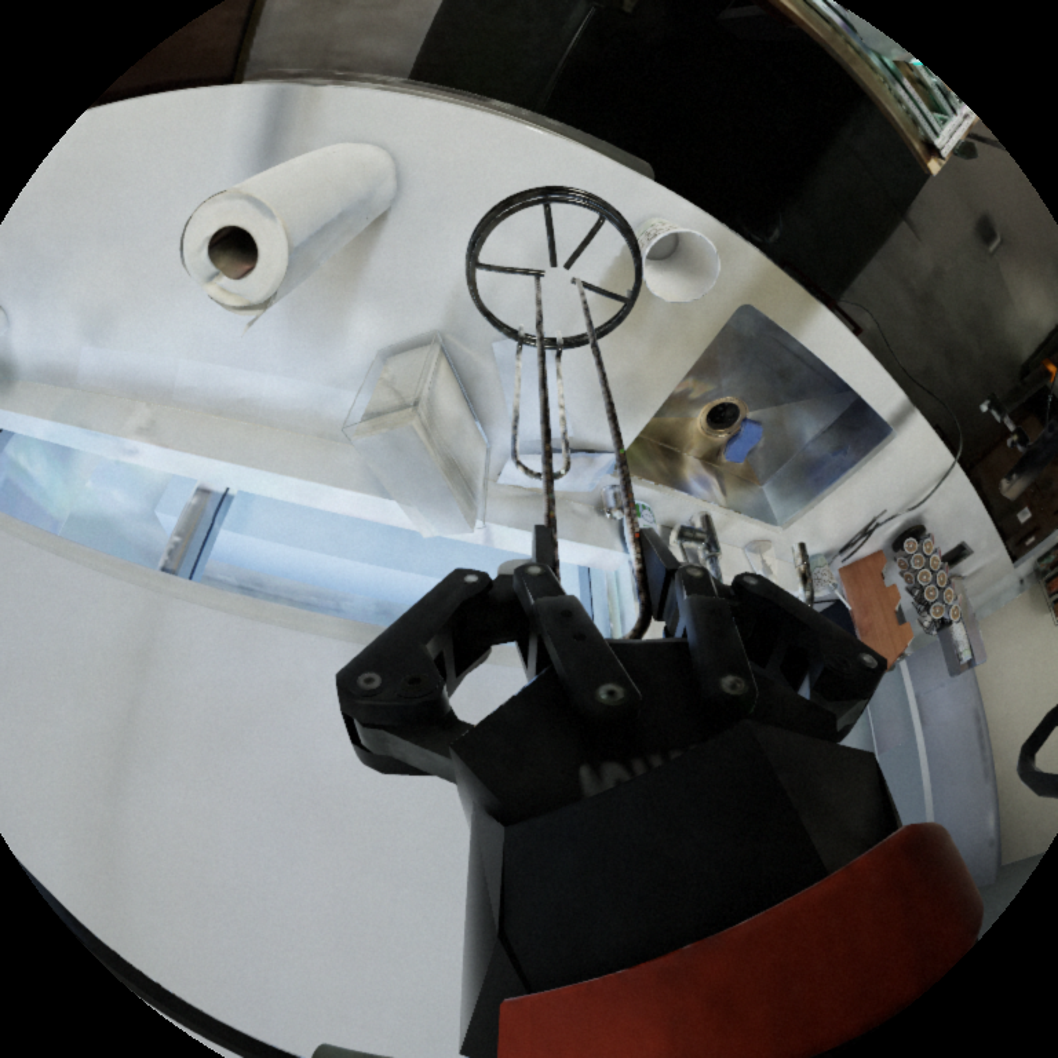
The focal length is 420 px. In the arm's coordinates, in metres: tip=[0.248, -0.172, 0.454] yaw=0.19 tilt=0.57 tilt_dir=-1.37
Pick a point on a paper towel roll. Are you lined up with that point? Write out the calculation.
Paper towel roll: at (229, 252)
Spot straight below the gripper: (548, 234)
Error right in the image ≈ -0.253 m
Error up in the image ≈ 0.083 m, ignoring height (the point only appears below the landing spot because of the viewpoint)
Image right, in the arm's axes = (cos(yaw), sin(yaw)) = (cos(0.19), sin(0.19)) = (0.982, 0.189)
Image up, in the arm's axes = (-sin(yaw), cos(yaw)) = (-0.189, 0.982)
Move = error right × image right + error up × image up = -0.253 × (0.982, 0.189) + 0.083 × (-0.189, 0.982) = (-0.264, 0.034) m
New position = tip + move = (0.248, -0.172) + (-0.264, 0.034) = (-0.016, -0.138) m
Length of the move = √((-0.264)² + 0.034²) = 0.266 m
Lined up (within 0.02 m)? 0.266 ≥ 0.02, so no
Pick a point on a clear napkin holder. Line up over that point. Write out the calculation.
Clear napkin holder: at (401, 372)
Spot straight below the gripper: (548, 234)
Error right in the image ≈ -0.183 m
Error up in the image ≈ -0.155 m
Image right, in the arm's axes = (cos(yaw), sin(yaw)) = (cos(0.19), sin(0.19)) = (0.982, 0.189)
Image up, in the arm's axes = (-sin(yaw), cos(yaw)) = (-0.189, 0.982)
Move = error right × image right + error up × image up = -0.183 × (0.982, 0.189) + (-0.155) × (-0.189, 0.982) = (-0.150, -0.187) m
New position = tip + move = (0.248, -0.172) + (-0.150, -0.187) = (0.098, -0.359) m
Length of the move = √((-0.150)² + (-0.187)²) = 0.240 m
Already lined up (within 0.02 m)? 0.240 ≥ 0.02, so no
